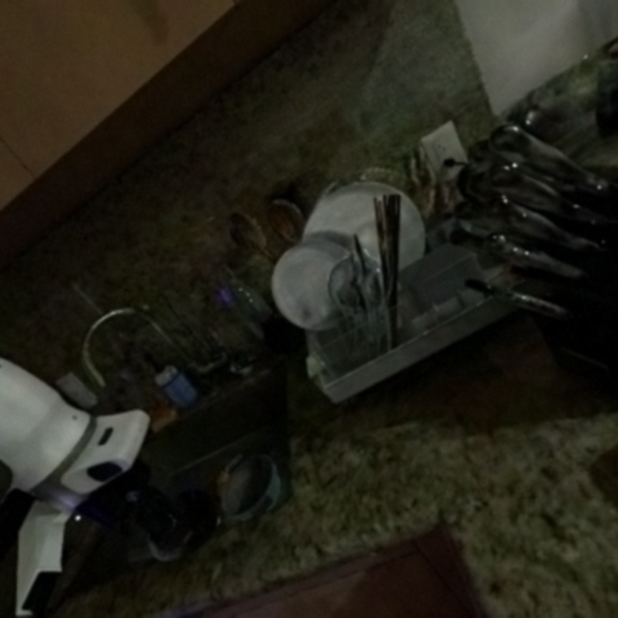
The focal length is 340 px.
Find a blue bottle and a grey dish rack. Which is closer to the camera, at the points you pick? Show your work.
Blue bottle: pixel (175, 388), depth ≈ 96.4 cm
Grey dish rack: pixel (331, 360), depth ≈ 52.1 cm
Comparison: 52.1 < 96.4
Closer to the camera: grey dish rack
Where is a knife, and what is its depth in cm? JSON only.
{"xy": [518, 192], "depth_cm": 29.7}
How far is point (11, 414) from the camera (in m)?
0.312
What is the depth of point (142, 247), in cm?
89.1
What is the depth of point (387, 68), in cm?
72.4
